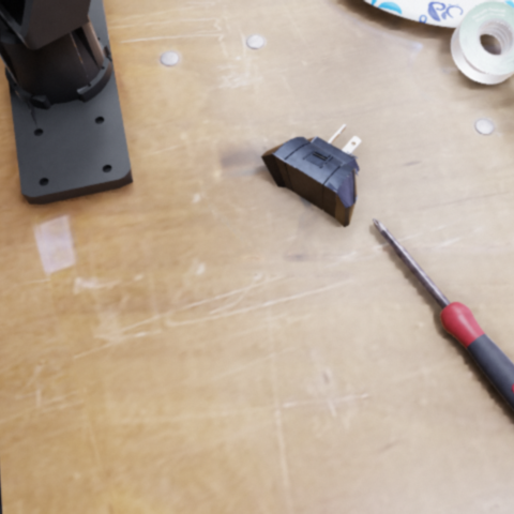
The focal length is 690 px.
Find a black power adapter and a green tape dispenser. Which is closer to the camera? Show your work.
Black power adapter: at (288, 167), depth ≈ 43.3 cm
Green tape dispenser: at (510, 36), depth ≈ 48.4 cm
Depths: 43.3 < 48.4
Closer: black power adapter
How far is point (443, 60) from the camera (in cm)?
51.1
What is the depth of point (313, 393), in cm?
39.7
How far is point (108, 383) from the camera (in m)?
0.397
